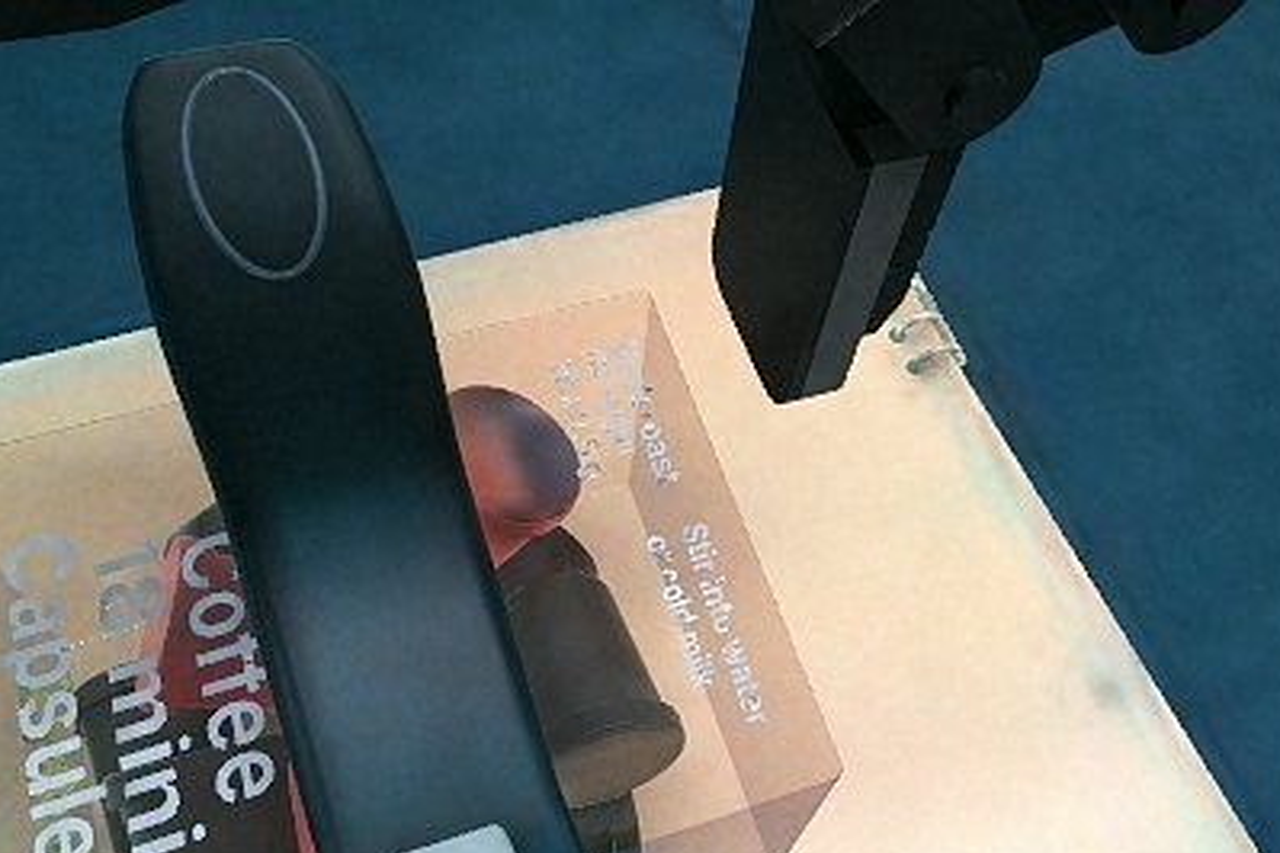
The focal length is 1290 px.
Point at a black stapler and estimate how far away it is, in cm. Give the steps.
Position in the image: (299, 405)
Edge pixels: (234, 555), (470, 487)
Size in pixels = √((470 − 234)² + (555 − 487)²) = 246 px
Real size ≈ 2.5 cm
Distance from the camera = focal length × real size / size in pixels = 1290 × 2.5 / 246 = 13.1 cm
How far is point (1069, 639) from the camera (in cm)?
27.6
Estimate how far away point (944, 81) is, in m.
0.097
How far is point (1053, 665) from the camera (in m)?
0.273
